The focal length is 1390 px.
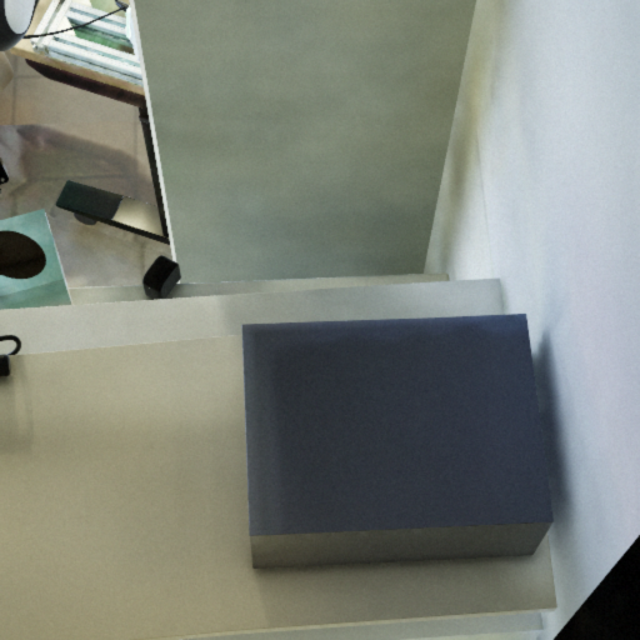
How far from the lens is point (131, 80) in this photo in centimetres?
264.0

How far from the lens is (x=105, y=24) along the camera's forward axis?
2658mm

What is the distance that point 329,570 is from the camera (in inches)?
53.17

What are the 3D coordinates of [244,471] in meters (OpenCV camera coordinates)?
(-0.076, 0.152, 1.391)

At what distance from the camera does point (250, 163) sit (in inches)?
77.96

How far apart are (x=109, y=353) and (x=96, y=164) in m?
2.083

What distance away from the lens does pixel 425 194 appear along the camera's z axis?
2.091 metres

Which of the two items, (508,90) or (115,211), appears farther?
(115,211)

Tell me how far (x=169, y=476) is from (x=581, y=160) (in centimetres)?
52.0

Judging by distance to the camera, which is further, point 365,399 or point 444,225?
point 444,225

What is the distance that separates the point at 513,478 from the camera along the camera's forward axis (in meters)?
1.270

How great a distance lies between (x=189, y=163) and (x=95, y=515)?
0.732 m

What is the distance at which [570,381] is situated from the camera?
1.244 m

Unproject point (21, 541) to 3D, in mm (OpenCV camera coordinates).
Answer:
(-291, 217, 1357)

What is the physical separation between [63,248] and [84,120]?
0.364 metres

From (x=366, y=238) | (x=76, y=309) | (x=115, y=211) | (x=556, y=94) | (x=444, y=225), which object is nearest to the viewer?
(x=556, y=94)

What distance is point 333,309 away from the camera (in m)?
1.552
